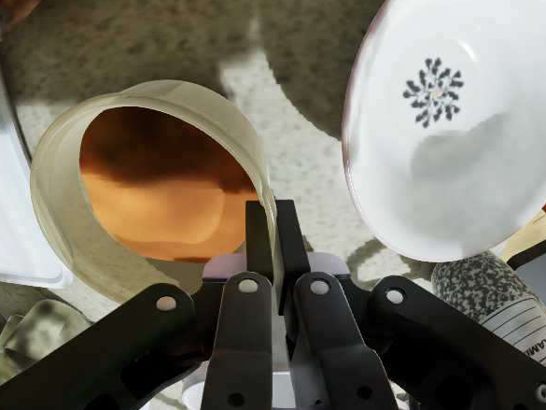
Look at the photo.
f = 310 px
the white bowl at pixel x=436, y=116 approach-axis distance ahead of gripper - 6 centimeters.
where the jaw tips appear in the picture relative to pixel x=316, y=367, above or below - Above.
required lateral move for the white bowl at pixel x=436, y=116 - Right.
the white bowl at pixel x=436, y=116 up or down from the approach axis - Up.
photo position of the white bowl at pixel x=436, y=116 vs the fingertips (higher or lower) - Higher.
